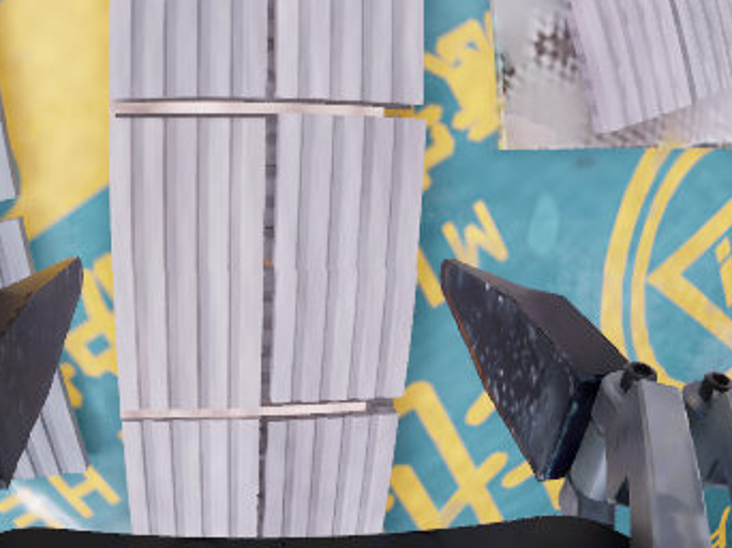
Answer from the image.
Question: The spot at (551,146) and the spot at (360,75): which one is nearer to the camera?
Answer: the spot at (360,75)

Question: Relative to the camera, is the spot at (11,343) nearer than the spot at (114,198)?
Answer: yes

Question: Could you work out the distance between the spot at (384,61) and the spot at (551,146), in m? No need to be exact.
Answer: 0.07 m

Question: Depth to the spot at (324,305), please. Answer in m. No need to be exact.
Answer: 0.19 m

Question: Tell me how far into the scene the spot at (384,61) sits, measured from the camera. Answer in m. No need to be exact.
Answer: 0.17 m

